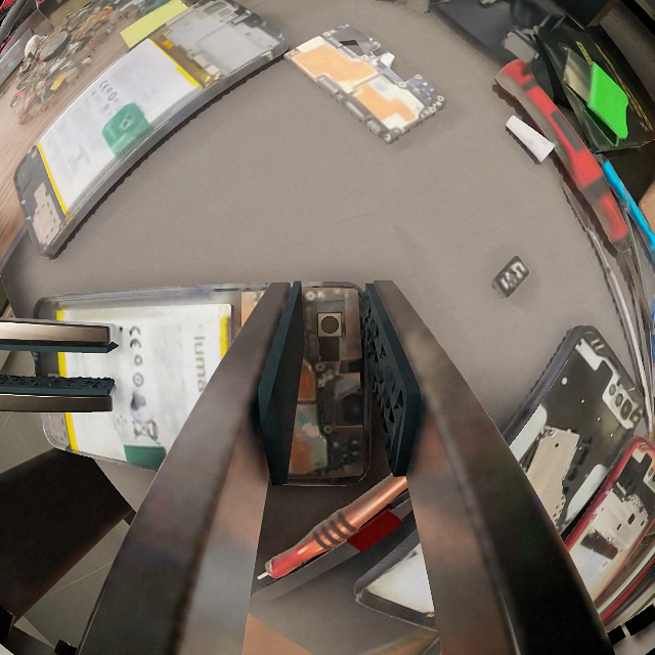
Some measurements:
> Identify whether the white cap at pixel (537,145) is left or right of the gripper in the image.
right
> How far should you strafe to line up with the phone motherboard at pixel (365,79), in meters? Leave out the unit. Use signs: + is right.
0.015
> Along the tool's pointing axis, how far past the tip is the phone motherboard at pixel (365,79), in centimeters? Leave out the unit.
5.3
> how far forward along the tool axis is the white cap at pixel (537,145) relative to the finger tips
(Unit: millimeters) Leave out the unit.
37
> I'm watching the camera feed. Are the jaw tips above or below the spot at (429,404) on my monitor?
Above.
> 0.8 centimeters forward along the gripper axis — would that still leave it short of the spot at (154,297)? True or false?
True.
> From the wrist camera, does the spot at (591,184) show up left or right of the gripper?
right
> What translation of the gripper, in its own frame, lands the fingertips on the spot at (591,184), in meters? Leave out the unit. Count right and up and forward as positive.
(0.111, 0.051, 0.027)
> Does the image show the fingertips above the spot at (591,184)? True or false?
False.
